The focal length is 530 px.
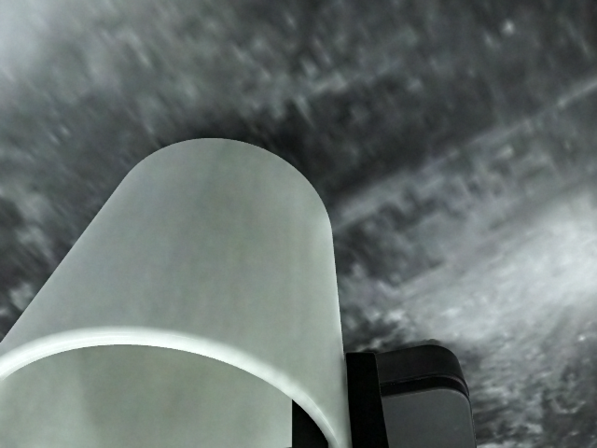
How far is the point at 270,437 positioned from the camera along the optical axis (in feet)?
0.507

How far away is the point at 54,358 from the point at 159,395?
0.132 ft

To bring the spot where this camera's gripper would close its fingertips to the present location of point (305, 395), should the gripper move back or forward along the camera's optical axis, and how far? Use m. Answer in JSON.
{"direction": "back", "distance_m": 0.037}

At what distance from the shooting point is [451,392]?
22.2cm

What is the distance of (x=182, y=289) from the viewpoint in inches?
3.94

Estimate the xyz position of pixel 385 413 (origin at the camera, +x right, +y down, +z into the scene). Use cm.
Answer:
(3.7, 8.1, 22.8)

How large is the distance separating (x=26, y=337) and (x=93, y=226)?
0.152 ft

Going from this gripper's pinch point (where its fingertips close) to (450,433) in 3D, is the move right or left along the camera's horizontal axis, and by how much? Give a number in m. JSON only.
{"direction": "right", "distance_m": 0.058}

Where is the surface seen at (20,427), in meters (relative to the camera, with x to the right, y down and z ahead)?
(-0.065, 0.048, 0.126)

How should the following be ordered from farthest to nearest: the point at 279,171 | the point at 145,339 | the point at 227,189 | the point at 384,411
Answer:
1. the point at 384,411
2. the point at 279,171
3. the point at 227,189
4. the point at 145,339

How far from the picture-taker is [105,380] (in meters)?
0.161

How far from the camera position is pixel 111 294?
9.8cm

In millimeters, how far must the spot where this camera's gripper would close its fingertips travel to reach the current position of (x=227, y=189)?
57

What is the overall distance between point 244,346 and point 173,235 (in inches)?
1.38

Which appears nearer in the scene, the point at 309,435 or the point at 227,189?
the point at 309,435

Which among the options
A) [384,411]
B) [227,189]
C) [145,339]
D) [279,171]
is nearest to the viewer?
[145,339]

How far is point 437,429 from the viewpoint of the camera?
0.765 feet

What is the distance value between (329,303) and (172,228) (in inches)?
1.68

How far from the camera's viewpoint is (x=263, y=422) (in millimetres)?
161

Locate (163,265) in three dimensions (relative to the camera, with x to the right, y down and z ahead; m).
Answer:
(-0.027, 0.008, 0.106)

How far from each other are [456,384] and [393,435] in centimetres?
3.7

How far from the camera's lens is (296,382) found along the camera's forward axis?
95mm

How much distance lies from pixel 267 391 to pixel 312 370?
0.075 meters

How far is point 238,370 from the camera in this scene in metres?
0.185

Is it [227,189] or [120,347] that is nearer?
[227,189]

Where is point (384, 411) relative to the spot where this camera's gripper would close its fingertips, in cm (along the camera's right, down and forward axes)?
(2.8, 4.0, 9.5)

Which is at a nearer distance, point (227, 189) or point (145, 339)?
point (145, 339)
